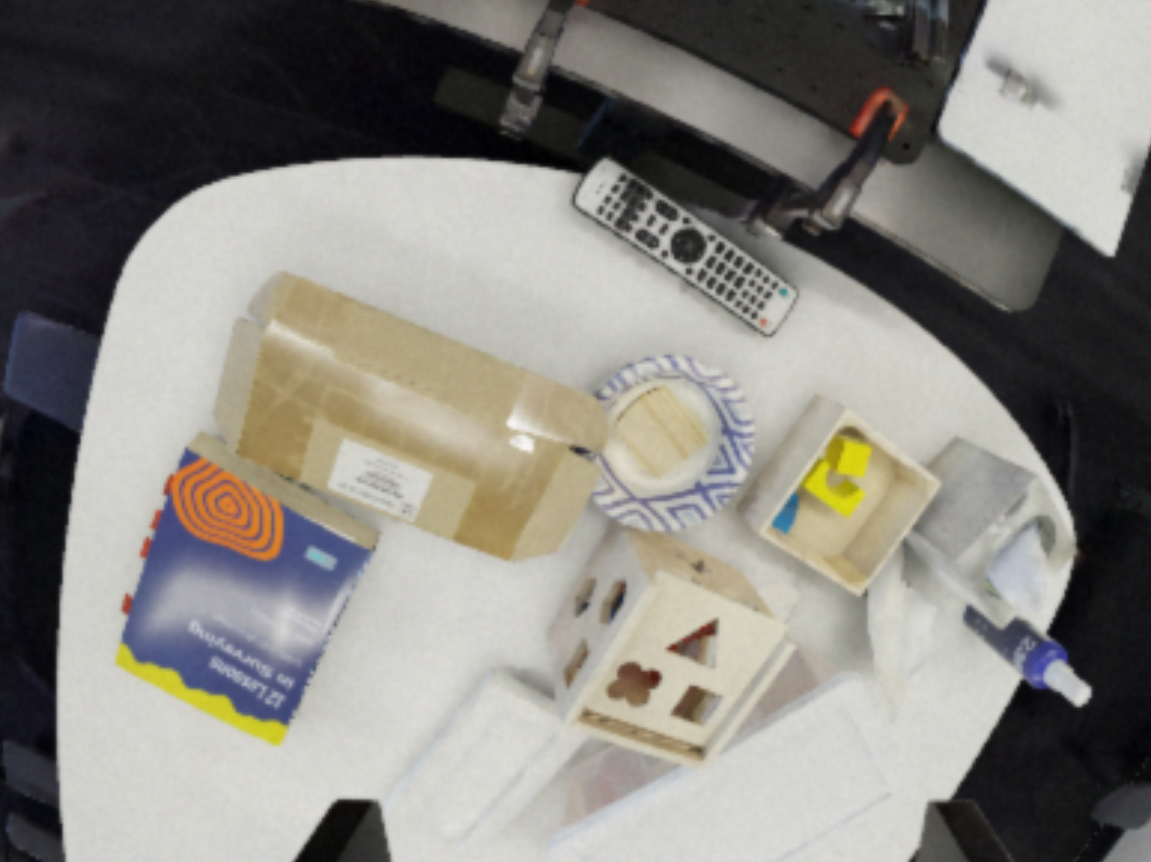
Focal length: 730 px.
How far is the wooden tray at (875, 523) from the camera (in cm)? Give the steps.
Real span ~ 13.2 cm
Edge pixels: (795, 557), (881, 435)
Span in the image = sqrt((881 - 795)**2 + (557 - 435)**2) = 149 px
Depth = focal length * real span / span in the image = 730 * 13.2 / 149 = 64.7 cm
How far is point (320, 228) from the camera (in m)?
0.519
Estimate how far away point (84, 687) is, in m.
0.582
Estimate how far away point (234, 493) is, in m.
0.522
